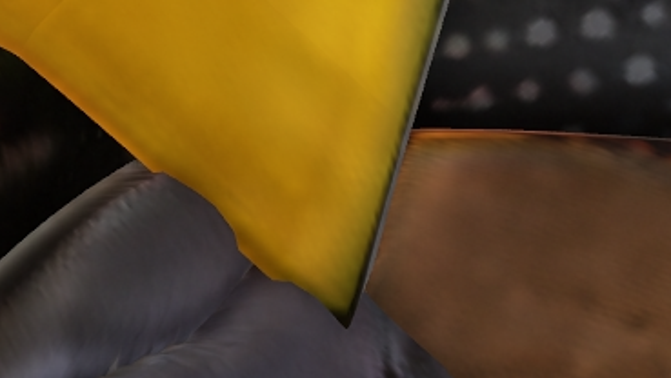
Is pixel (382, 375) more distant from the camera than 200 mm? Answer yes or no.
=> Yes.
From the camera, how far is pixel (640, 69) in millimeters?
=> Around 448 mm.
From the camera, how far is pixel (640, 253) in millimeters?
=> Around 430 mm.
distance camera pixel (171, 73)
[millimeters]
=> Around 412 mm.
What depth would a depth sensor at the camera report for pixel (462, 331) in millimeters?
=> Around 423 mm.
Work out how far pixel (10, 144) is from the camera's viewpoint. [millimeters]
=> Around 421 mm.
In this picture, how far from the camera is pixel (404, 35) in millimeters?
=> Around 423 mm.
